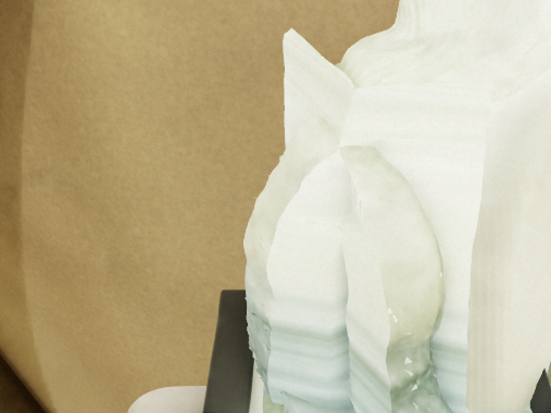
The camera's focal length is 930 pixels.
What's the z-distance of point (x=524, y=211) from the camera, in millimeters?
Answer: 116 mm
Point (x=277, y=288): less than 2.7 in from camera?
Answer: nope
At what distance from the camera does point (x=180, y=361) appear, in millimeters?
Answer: 325 mm
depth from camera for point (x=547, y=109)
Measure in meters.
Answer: 0.109 m
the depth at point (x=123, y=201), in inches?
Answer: 11.5 in
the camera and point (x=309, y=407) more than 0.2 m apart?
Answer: nope
